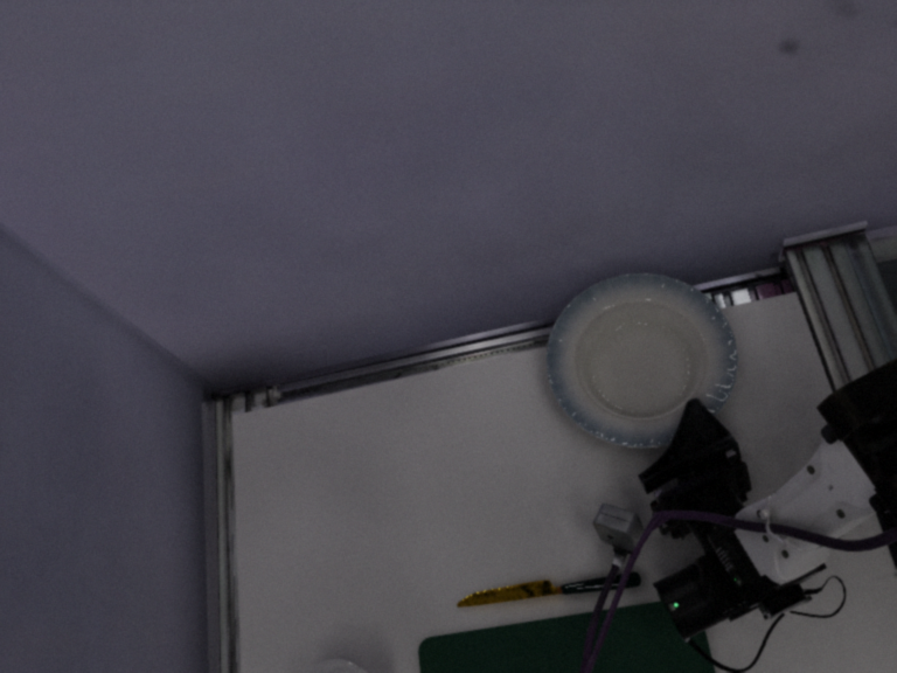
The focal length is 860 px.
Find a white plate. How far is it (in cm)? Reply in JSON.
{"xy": [631, 389], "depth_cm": 98.0}
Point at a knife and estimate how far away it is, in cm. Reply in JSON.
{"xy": [536, 585], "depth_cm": 91.7}
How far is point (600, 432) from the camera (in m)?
0.931
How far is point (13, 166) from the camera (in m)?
0.717
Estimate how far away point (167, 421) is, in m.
1.014
